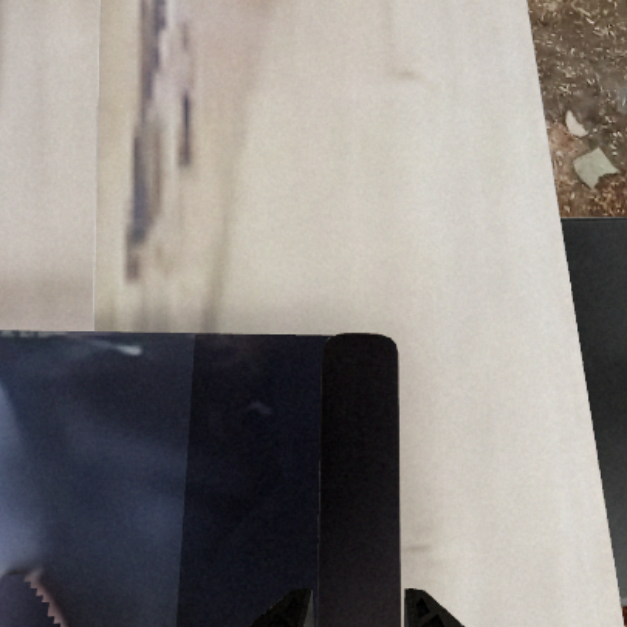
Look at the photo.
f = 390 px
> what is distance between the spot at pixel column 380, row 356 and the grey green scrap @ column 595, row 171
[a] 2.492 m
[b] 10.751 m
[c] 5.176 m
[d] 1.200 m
d
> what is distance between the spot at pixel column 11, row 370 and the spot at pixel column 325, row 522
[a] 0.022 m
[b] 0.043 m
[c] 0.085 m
c
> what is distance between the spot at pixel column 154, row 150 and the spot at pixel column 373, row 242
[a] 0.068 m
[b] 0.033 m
a
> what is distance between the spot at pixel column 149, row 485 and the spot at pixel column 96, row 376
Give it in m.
0.030 m
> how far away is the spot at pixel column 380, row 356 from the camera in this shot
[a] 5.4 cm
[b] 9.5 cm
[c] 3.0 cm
b
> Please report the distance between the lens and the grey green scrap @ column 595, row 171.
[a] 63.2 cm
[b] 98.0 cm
b
